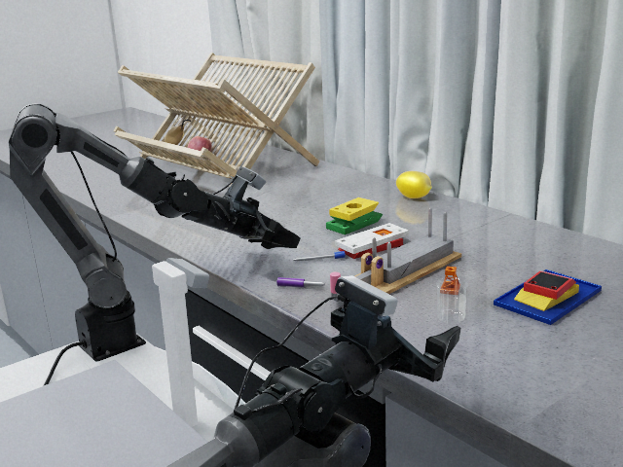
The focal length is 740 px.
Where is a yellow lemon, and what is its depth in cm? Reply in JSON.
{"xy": [417, 184], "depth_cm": 165.8}
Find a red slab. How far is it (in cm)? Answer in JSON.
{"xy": [532, 285], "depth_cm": 117.6}
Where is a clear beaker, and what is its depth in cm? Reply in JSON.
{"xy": [453, 306], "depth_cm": 112.0}
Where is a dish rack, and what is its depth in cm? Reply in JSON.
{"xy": [225, 111], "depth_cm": 187.7}
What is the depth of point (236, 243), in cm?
148.8
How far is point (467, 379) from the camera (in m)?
0.992
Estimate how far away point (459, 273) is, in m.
1.306
